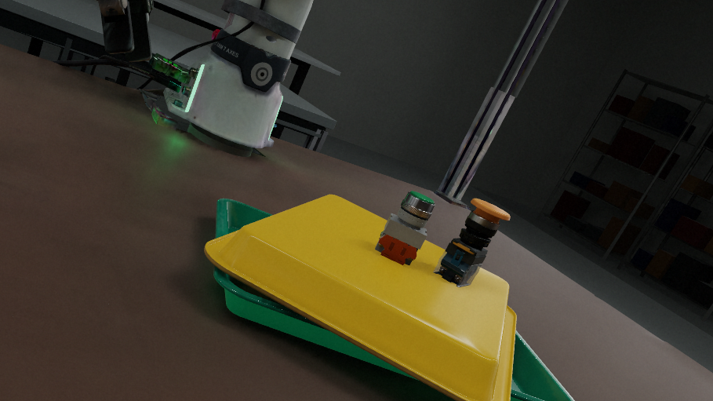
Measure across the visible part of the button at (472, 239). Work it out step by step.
Real size ≈ 8.0 cm
Opposite edges: (448, 281), (493, 204)
Apparent size = √((493 − 448)² + (281 − 204)²) = 89 px
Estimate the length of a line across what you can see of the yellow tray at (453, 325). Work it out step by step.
Real size ≈ 26.1 cm
Opposite edges: (261, 219), (513, 358)
Apparent size = √((513 − 261)² + (358 − 219)²) = 288 px
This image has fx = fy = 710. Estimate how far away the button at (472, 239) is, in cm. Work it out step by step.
Distance from the camera = focal length × real size / apparent size = 710 × 8.0 / 89 = 63.8 cm
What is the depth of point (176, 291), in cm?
56.6
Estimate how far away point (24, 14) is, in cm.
170.1
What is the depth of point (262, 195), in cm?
95.5
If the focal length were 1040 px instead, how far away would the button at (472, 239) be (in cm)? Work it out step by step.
Distance from the camera = focal length × real size / apparent size = 1040 × 8.0 / 89 = 93.5 cm
